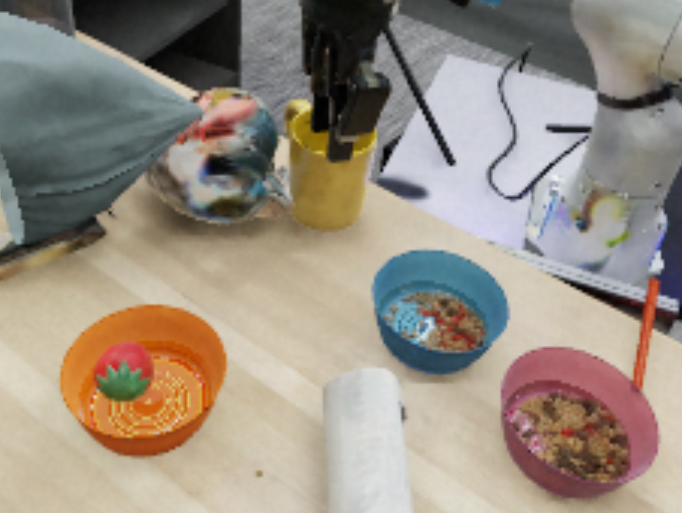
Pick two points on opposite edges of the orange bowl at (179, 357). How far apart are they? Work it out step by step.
Physical size ≈ 12.2 cm
Edges: (87, 434), (202, 319)
Size in pixels = √((202 - 87)² + (434 - 319)²) = 163 px
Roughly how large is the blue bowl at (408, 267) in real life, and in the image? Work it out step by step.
Physical size ≈ 12.2 cm
Edges: (386, 259), (482, 355)
Size in pixels = √((482 - 386)² + (355 - 259)²) = 136 px
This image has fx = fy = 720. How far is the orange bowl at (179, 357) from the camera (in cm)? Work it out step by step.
Distance = focal length × physical size / size in pixels = 720 × 12.2 / 163 = 53.9 cm
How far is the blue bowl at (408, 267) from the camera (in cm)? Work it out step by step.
Distance = focal length × physical size / size in pixels = 720 × 12.2 / 136 = 64.6 cm
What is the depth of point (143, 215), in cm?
73.3
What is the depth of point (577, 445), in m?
0.564
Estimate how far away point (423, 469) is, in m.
0.547
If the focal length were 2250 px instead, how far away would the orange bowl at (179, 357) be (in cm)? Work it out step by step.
Distance = focal length × physical size / size in pixels = 2250 × 12.2 / 163 = 168.4 cm
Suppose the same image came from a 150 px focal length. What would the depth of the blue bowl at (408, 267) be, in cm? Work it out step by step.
Distance = focal length × physical size / size in pixels = 150 × 12.2 / 136 = 13.5 cm
